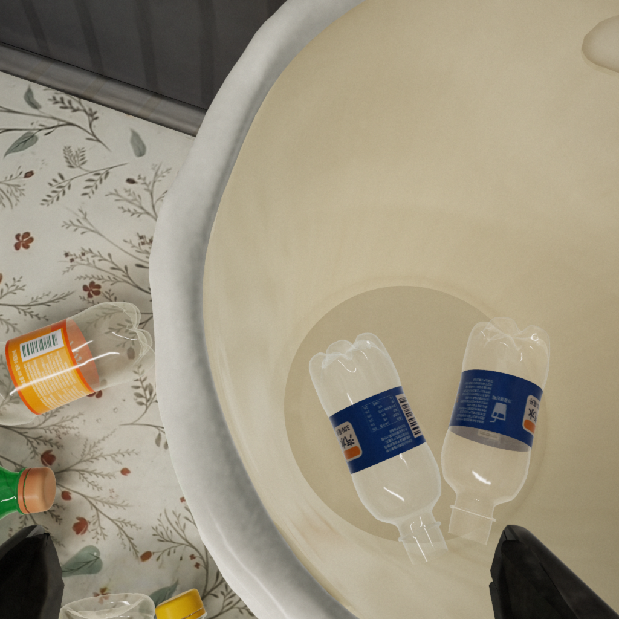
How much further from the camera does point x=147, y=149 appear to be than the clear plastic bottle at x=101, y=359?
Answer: Approximately 12 centimeters.
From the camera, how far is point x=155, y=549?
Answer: Depth: 41 centimeters.
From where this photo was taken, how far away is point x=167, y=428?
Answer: Roughly 15 centimeters.
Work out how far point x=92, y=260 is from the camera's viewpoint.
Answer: Depth: 48 centimeters.
